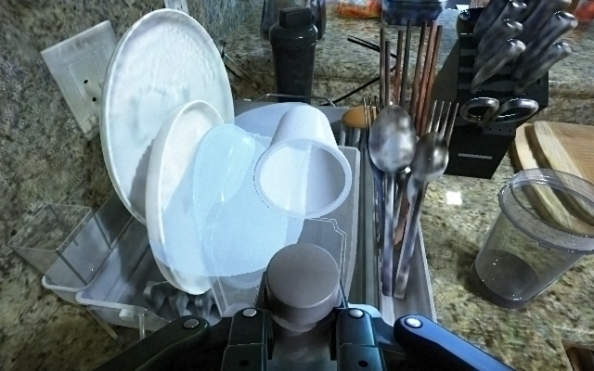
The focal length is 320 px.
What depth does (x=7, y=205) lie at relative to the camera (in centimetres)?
33.0

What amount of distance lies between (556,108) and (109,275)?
0.861 metres

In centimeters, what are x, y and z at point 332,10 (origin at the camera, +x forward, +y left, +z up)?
(99.8, -11.1, 54.2)

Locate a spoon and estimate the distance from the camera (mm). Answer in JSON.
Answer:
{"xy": [392, 152], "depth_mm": 302}

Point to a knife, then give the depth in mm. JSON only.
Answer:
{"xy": [544, 38], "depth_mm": 389}

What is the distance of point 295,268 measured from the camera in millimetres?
118

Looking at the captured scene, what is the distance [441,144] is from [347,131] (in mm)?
339

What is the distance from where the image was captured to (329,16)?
37.56 inches

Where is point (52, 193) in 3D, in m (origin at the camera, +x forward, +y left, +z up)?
(0.379, 0.288, -0.009)

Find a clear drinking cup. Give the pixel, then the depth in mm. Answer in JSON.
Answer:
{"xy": [525, 243], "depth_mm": 327}

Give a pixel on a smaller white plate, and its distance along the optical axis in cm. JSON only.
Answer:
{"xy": [172, 162], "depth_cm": 29.2}

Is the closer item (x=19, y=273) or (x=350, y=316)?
(x=350, y=316)

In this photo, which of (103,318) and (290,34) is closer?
(103,318)

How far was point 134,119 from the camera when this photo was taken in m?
0.313

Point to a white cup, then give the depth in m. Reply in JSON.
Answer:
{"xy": [289, 183], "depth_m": 0.299}

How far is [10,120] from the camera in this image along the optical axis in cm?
32.3

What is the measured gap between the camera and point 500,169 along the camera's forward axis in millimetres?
606

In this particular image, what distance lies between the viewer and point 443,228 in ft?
1.641

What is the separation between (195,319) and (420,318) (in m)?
0.076

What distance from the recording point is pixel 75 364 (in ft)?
1.177

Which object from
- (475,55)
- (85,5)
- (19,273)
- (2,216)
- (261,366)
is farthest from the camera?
(475,55)

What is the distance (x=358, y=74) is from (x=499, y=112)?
1.052ft
